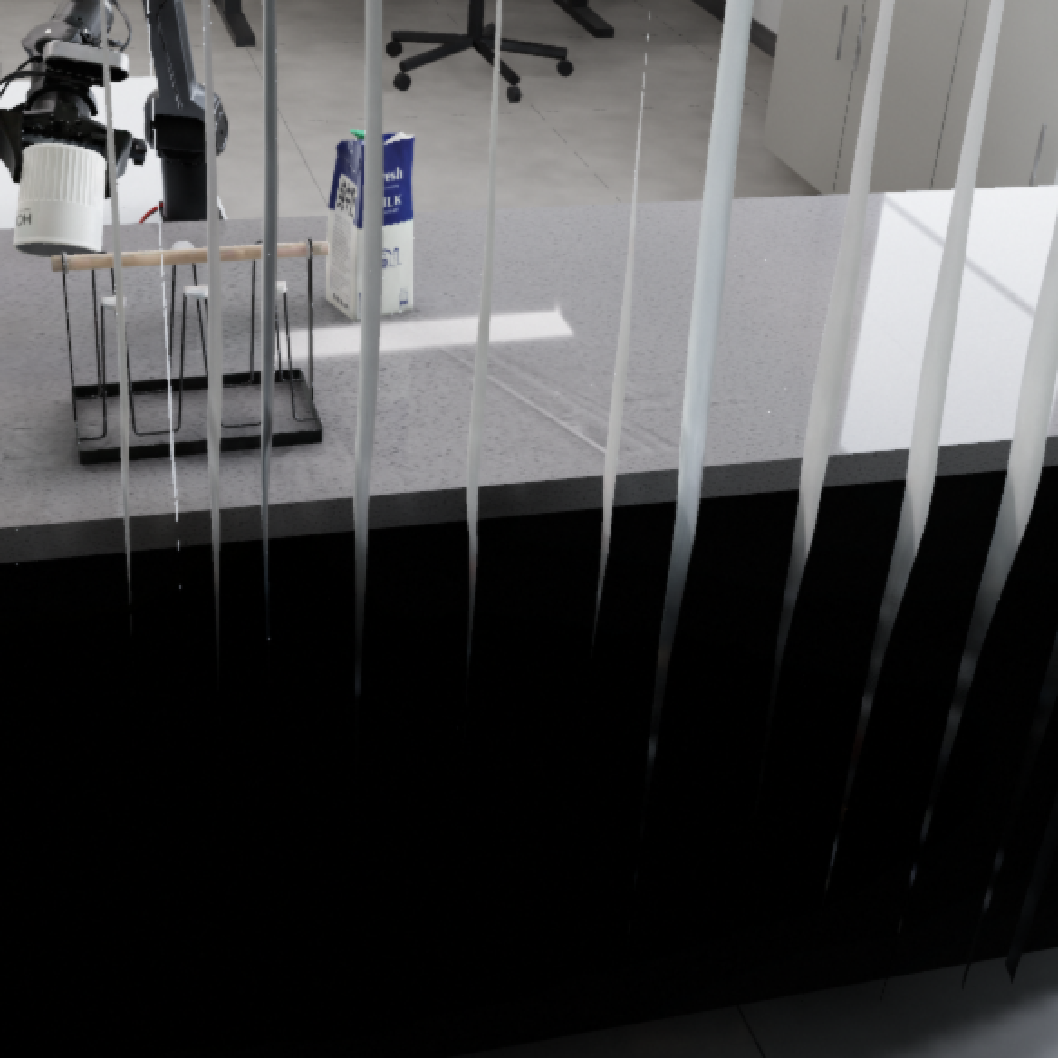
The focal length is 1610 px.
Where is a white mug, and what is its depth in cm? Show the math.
Pixel: (40, 198)
Edges: (18, 197), (103, 205)
Apparent size = √((103 - 18)² + (205 - 197)²) = 85 px
True size ≈ 7.7 cm
Depth = focal length × true size / apparent size = 1610 × 7.7 / 85 = 145.8 cm
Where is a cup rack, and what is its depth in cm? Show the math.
Pixel: (62, 259)
Edges: (82, 255), (92, 463)
Apparent size = √((92 - 82)² + (463 - 255)²) = 208 px
True size ≈ 18.7 cm
Depth = focal length × true size / apparent size = 1610 × 18.7 / 208 = 144.7 cm
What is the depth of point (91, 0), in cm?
171.8
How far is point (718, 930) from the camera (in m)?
1.939
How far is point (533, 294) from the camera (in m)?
1.845
